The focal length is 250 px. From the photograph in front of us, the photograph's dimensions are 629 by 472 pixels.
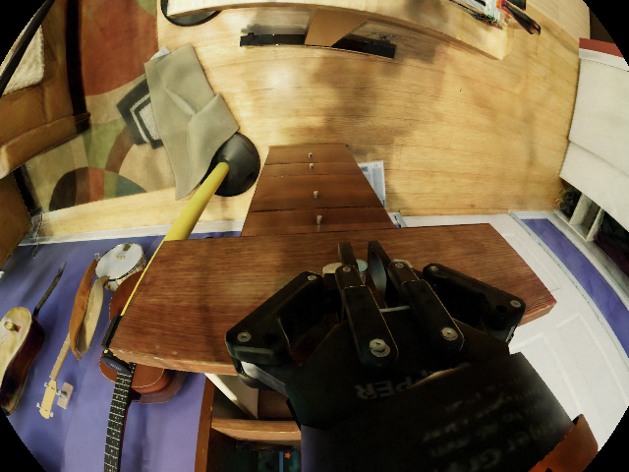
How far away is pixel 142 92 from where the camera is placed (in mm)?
840

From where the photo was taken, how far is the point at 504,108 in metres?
0.986

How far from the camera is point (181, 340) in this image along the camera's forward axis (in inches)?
5.01

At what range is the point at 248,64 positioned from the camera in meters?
0.863

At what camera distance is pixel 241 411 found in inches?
14.17

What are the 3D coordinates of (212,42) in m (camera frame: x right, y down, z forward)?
(-0.445, -0.844, 0.778)

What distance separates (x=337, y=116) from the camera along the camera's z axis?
1.039 meters

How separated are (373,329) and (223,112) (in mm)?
1112

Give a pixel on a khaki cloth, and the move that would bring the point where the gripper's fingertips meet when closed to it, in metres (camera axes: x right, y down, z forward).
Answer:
[183, 84], offset (-0.612, -0.685, 0.669)

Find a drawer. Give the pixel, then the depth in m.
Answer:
[303, 151], 1.011 m

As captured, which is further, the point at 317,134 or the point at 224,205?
the point at 224,205

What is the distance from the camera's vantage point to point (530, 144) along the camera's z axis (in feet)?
3.625

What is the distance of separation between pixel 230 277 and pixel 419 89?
1.213 meters

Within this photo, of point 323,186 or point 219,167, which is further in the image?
point 219,167

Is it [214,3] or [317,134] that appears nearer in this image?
[214,3]

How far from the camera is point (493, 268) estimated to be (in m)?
0.171

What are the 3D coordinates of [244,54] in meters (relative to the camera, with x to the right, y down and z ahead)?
(-0.304, -0.784, 0.834)

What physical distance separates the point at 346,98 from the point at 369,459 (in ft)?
3.848

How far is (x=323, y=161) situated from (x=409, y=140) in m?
0.532
